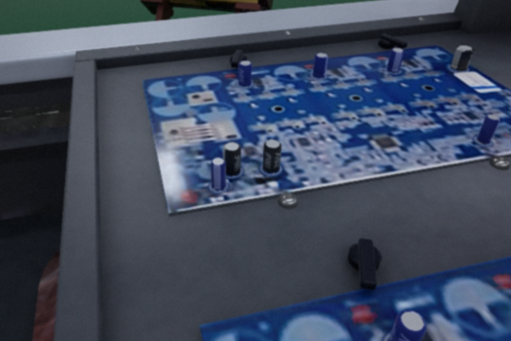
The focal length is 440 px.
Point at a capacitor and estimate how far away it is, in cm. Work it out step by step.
Position in the image: (460, 52)
Edge pixels: (457, 70), (466, 45)
Span in pixels = √((466 − 457)² + (70 − 45)²) = 27 px
Physical span ≈ 1.3 cm
Depth = focal length × physical span / span in pixels = 440 × 1.3 / 27 = 21.2 cm
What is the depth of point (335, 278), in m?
0.121
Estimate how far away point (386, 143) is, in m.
0.170
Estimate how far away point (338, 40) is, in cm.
25.2
